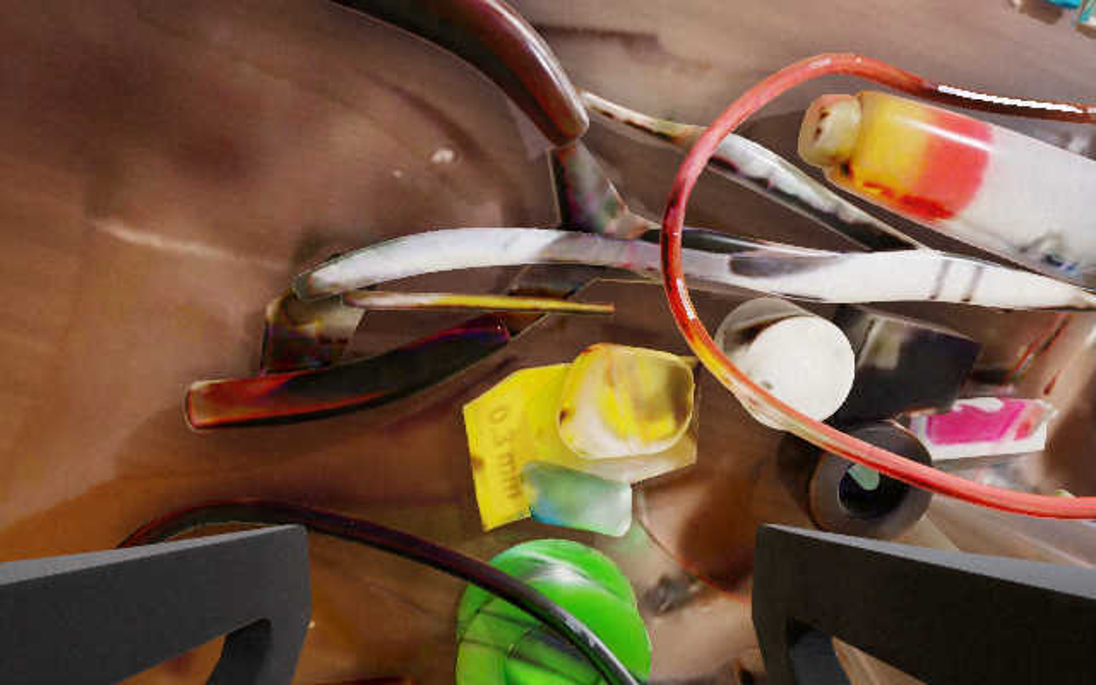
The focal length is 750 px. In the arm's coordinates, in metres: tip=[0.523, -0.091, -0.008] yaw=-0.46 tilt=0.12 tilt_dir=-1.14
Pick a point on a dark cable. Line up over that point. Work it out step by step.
Dark cable: at (158, 526)
Spot straight below the gripper: (506, 372)
Gap right in the picture ~ -0.087 m
Gap up in the picture ~ -0.035 m
Picture right, in the arm's axes = (cos(yaw), sin(yaw)) = (cos(-0.46), sin(-0.46)) = (0.896, -0.444)
Picture up, in the arm's axes = (-sin(yaw), cos(yaw)) = (0.444, 0.896)
Move = gap right * picture right + gap up * picture up = -0.087 * (0.896, -0.444) + (-0.035) * (0.444, 0.896) = (-0.093, 0.007) m
Goal = tip + move = (0.523, -0.091) + (-0.093, 0.007) = (0.430, -0.084) m
Distance to move = sqrt((-0.093)**2 + 0.007**2) = 0.093 m
Lined up to begin with (within 0.02 m)? 0.093 >= 0.02, so no
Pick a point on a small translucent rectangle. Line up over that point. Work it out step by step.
Small translucent rectangle: at (605, 509)
Spot straight below the gripper: (506, 372)
Gap right in the picture ~ 0.024 m
Gap up in the picture ~ -0.036 m
Picture right, in the arm's axes = (cos(yaw), sin(yaw)) = (cos(-0.46), sin(-0.46)) = (0.896, -0.444)
Picture up, in the arm's axes = (-sin(yaw), cos(yaw)) = (0.444, 0.896)
Move = gap right * picture right + gap up * picture up = 0.024 * (0.896, -0.444) + (-0.036) * (0.444, 0.896) = (0.006, -0.043) m
Goal = tip + move = (0.523, -0.091) + (0.006, -0.043) = (0.529, -0.134) m
Distance to move = sqrt(0.006**2 + (-0.043)**2) = 0.043 m
Lined up to begin with (within 0.02 m)? 0.043 >= 0.02, so no
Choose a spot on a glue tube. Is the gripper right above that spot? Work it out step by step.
Glue tube: at (1050, 190)
Spot straight below the gripper: (506, 372)
Gap right in the picture ~ 0.121 m
Gap up in the picture ~ 0.047 m
Picture right, in the arm's axes = (cos(yaw), sin(yaw)) = (cos(-0.46), sin(-0.46)) = (0.896, -0.444)
Picture up, in the arm's axes = (-sin(yaw), cos(yaw)) = (0.444, 0.896)
Move = gap right * picture right + gap up * picture up = 0.121 * (0.896, -0.444) + 0.047 * (0.444, 0.896) = (0.129, -0.012) m
Goal = tip + move = (0.523, -0.091) + (0.129, -0.012) = (0.652, -0.103) m
Distance to move = sqrt(0.129**2 + (-0.012)**2) = 0.130 m
Lined up (within 0.02 m)? 0.130 >= 0.02, so no
